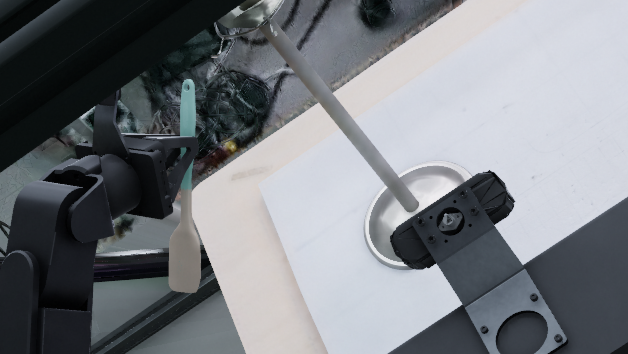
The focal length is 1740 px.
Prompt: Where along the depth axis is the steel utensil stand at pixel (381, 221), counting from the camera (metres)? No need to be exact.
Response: 2.1 m

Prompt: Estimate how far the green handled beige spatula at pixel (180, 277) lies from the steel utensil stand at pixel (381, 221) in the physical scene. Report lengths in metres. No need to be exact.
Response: 0.4 m

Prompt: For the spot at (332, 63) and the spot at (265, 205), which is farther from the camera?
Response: the spot at (332, 63)

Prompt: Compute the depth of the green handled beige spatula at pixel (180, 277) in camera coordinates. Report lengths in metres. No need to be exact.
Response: 1.7 m

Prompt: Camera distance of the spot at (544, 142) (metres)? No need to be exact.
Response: 2.0 m

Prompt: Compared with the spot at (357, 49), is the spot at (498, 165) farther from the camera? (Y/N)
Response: N

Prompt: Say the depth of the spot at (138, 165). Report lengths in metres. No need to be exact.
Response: 1.6 m

